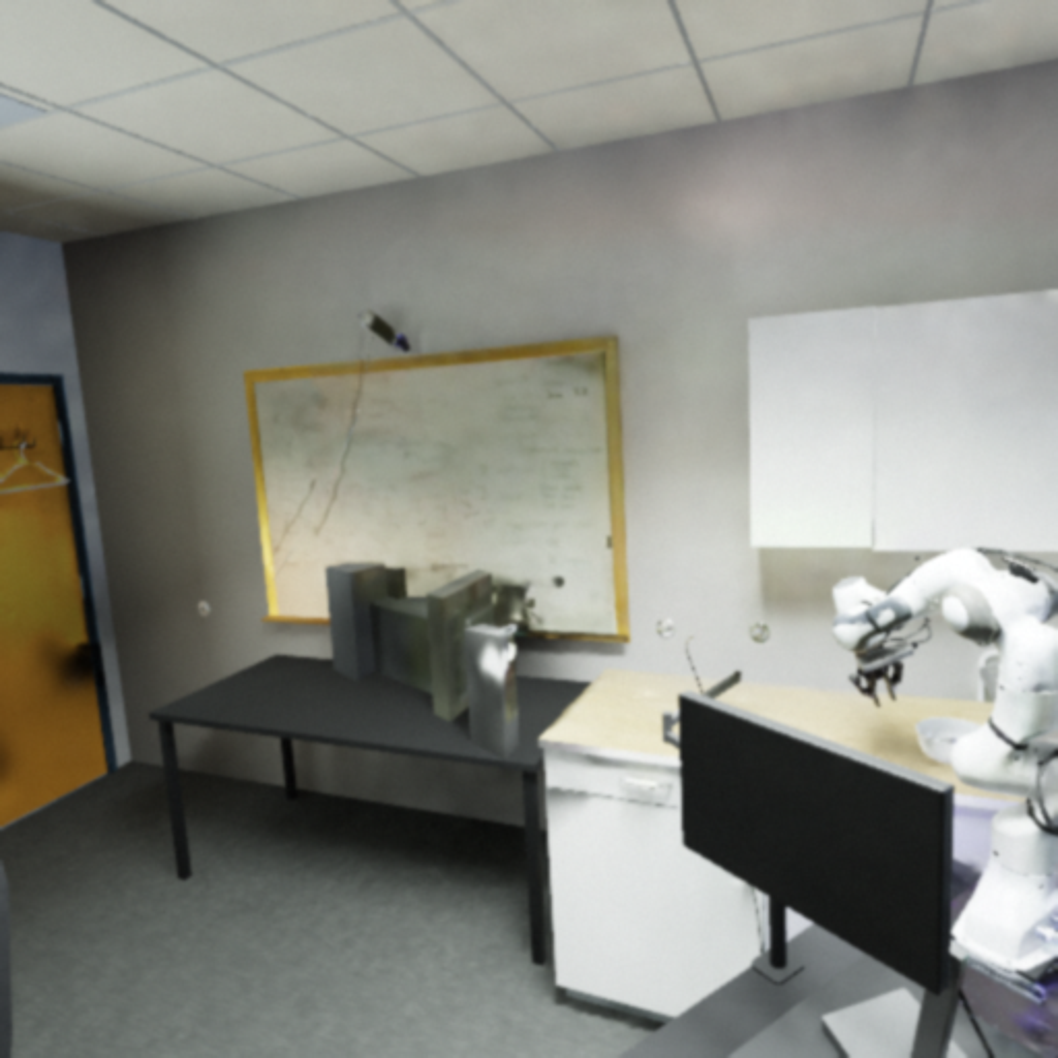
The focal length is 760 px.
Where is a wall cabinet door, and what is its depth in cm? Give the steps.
Location: (808, 476)
Edges: (812, 312), (812, 547)
Span in pixels = 547 − 312 = 235 px
Actual span ≈ 75.4 cm
Depth = focal length × actual span / span in pixels = 760 × 75.4 / 235 = 243.8 cm
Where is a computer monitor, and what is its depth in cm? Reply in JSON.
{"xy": [833, 848], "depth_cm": 114.1}
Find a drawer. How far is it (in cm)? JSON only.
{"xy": [637, 778], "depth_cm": 214.8}
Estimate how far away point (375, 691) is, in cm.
318.2
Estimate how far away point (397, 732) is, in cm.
274.9
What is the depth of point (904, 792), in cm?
103.4
